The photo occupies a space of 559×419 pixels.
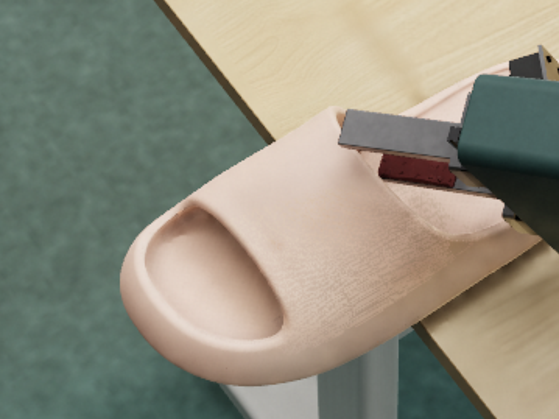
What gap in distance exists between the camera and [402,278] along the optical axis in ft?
4.872

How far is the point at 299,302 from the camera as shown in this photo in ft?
4.840

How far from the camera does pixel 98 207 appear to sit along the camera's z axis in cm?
228.0

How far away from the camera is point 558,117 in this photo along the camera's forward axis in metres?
1.352

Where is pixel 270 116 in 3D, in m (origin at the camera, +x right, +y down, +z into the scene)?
(-0.005, -0.047, 1.579)

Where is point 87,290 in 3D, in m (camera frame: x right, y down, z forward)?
(-0.137, 0.058, 2.248)

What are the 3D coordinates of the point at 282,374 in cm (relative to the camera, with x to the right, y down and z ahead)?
(0.2, 7.9, 148.8)

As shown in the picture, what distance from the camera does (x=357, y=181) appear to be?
57.78 inches

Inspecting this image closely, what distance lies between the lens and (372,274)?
4.848 ft

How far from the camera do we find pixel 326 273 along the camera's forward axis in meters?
1.473

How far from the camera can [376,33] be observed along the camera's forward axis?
5.251 feet

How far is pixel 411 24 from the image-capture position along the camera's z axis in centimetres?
160.3
